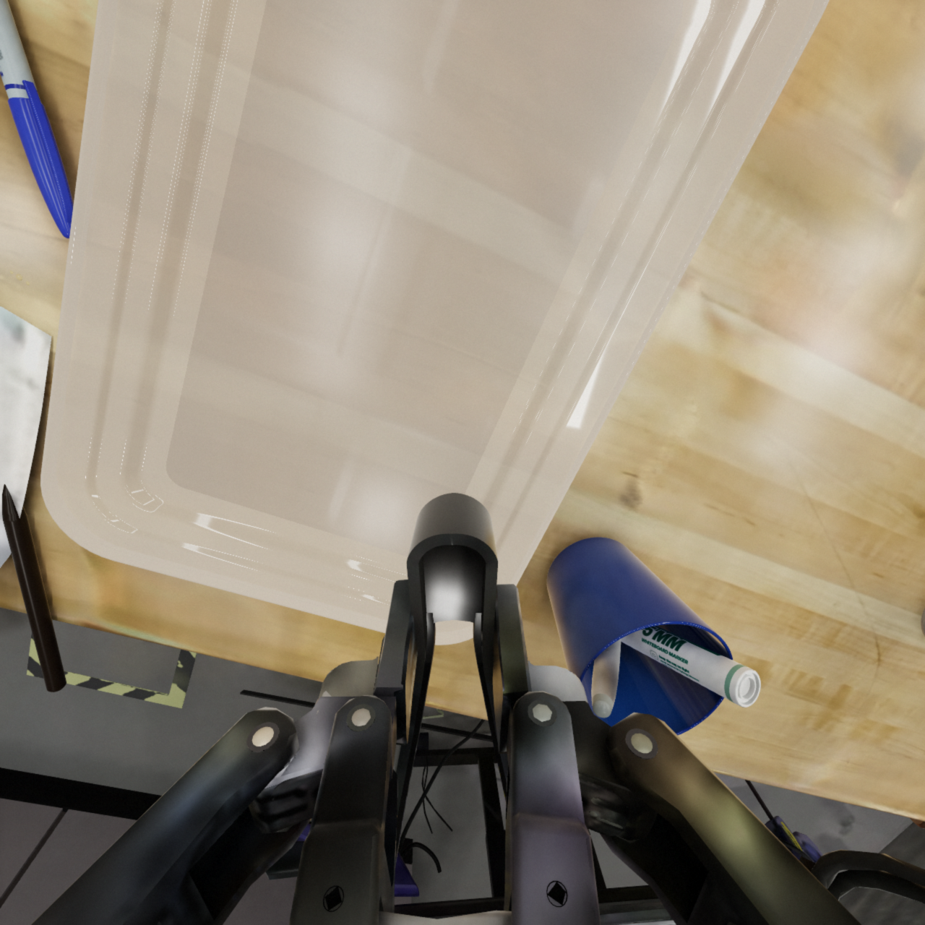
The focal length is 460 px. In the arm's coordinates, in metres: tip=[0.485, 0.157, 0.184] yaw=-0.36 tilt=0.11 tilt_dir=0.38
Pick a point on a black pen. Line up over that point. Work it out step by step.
Black pen: at (20, 535)
Where the gripper would land: (438, 452)
Error right in the picture ≈ -0.242 m
Error up in the picture ≈ -0.043 m
Picture right, in the arm's axes = (cos(yaw), sin(yaw)) = (cos(-0.36), sin(-0.36)) = (0.936, -0.352)
Picture up, in the arm's axes = (-sin(yaw), cos(yaw)) = (0.352, 0.936)
Move = error right * picture right + error up * picture up = -0.242 * (0.936, -0.352) + (-0.043) * (0.352, 0.936) = (-0.242, 0.045) m
New position = tip + move = (0.485, 0.157) + (-0.242, 0.045) = (0.243, 0.202) m
Distance to move = sqrt((-0.242)^2 + 0.045^2) = 0.246 m
Lined up before the move (within 0.02 m)? 0.246 >= 0.02, so no
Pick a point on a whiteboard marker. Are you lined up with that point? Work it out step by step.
Whiteboard marker: at (707, 661)
Where the gripper would land: (438, 452)
Error right in the picture ≈ 0.127 m
Error up in the picture ≈ -0.081 m
Picture right, in the arm's axes = (cos(yaw), sin(yaw)) = (cos(-0.36), sin(-0.36)) = (0.936, -0.352)
Picture up, in the arm's axes = (-sin(yaw), cos(yaw)) = (0.352, 0.936)
Move = error right * picture right + error up * picture up = 0.127 * (0.936, -0.352) + (-0.081) * (0.352, 0.936) = (0.090, -0.121) m
New position = tip + move = (0.485, 0.157) + (0.090, -0.121) = (0.575, 0.036) m
Distance to move = sqrt(0.090^2 + (-0.121)^2) = 0.151 m
Lined up (within 0.02 m)? 0.151 >= 0.02, so no
